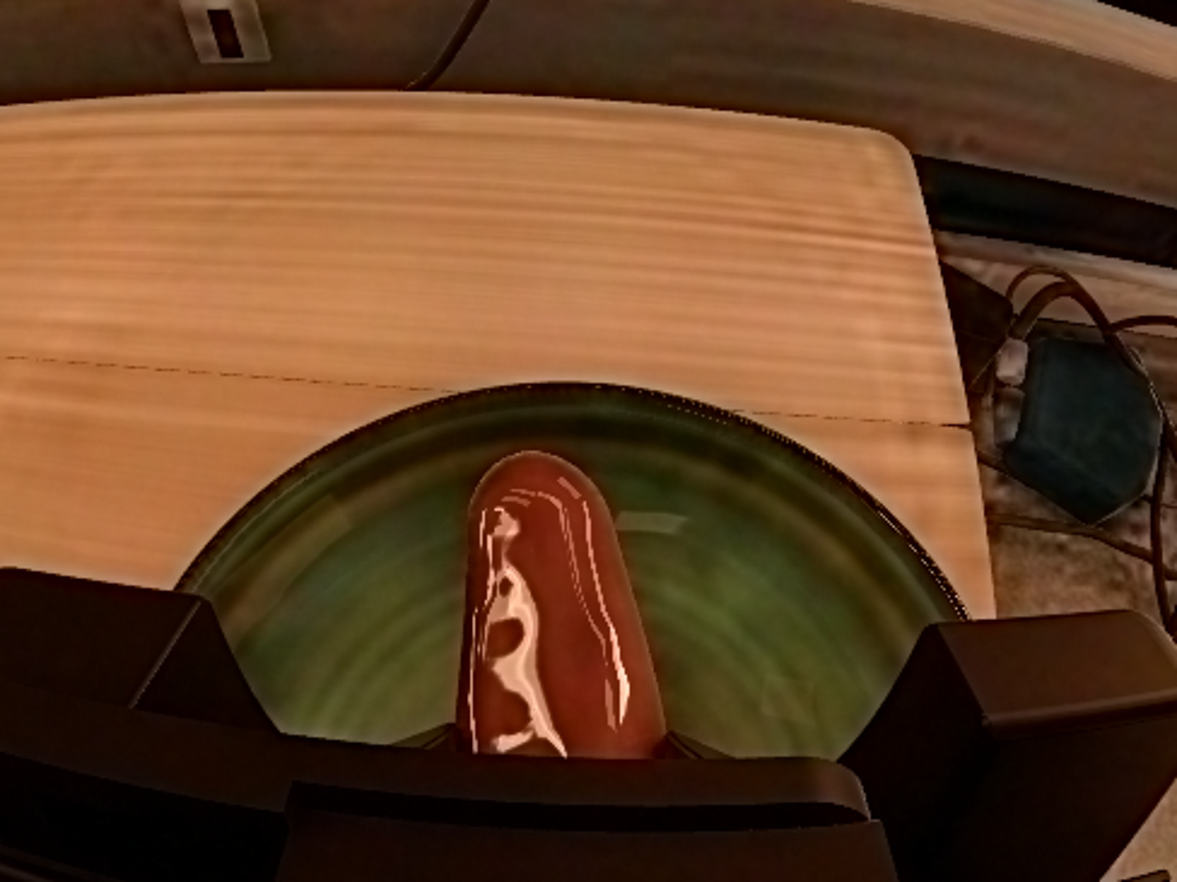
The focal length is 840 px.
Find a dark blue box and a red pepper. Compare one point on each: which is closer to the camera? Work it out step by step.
Dark blue box: pixel (1101, 401), depth: about 71.2 cm
Red pepper: pixel (534, 632), depth: about 14.0 cm
Comparison: 14.0 < 71.2
Closer: red pepper
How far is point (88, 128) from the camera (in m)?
0.321
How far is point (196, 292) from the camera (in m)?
0.275
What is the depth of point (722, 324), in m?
0.274
